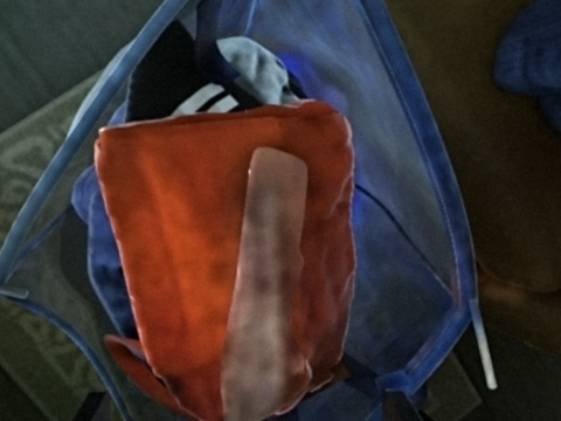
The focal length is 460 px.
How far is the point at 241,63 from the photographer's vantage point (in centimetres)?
43.9

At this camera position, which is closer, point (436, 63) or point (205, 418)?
point (205, 418)

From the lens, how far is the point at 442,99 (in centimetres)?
52.8

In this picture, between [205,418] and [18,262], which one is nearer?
[18,262]

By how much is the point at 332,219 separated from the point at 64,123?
62.9 cm

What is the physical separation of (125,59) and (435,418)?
43.70 inches

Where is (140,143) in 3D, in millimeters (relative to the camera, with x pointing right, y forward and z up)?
(-87, 280, 42)

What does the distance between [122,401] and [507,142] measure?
487 mm

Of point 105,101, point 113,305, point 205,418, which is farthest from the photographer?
point 113,305

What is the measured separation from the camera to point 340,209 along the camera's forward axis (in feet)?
1.254

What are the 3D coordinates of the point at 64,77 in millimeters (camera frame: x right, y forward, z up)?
(-385, 793, 237)

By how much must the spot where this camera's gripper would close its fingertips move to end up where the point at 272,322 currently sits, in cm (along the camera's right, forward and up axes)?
(0.6, 15.2, -1.1)

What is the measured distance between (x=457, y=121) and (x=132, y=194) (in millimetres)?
393

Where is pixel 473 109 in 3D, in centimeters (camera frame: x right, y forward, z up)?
(21.4, 53.3, 11.3)

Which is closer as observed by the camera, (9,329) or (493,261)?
(493,261)

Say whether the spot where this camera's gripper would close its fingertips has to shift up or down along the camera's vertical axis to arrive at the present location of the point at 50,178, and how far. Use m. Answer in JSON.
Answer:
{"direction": "up", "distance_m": 0.082}

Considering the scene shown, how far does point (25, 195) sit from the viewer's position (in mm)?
787

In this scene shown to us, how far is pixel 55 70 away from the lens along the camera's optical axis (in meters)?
0.787

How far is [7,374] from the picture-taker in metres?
0.815

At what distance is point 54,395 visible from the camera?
0.838 meters

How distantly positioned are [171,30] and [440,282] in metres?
0.311

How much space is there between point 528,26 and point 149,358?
476 mm

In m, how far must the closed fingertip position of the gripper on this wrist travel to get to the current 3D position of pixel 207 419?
0.217

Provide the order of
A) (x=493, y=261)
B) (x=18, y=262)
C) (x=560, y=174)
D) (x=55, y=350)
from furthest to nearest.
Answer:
(x=55, y=350), (x=493, y=261), (x=560, y=174), (x=18, y=262)

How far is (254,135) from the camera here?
0.307m

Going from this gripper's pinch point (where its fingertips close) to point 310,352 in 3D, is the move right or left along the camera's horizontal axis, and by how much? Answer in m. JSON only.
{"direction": "right", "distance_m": 0.034}

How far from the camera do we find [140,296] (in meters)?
0.321
